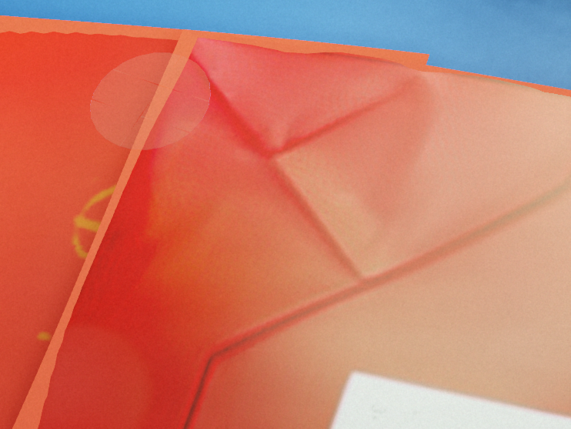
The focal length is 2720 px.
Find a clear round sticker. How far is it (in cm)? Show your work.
Pixel: (162, 110)
Edges: (94, 125), (206, 77)
Size in the image = sqrt((206 - 94)^2 + (125 - 77)^2) = 122 px
Real size ≈ 2.3 cm
Distance from the camera = focal length * real size / size in the image = 2720 * 2.3 / 122 = 51.3 cm
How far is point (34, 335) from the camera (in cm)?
49.9
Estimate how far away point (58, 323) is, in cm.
49.3
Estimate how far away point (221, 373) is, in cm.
47.9
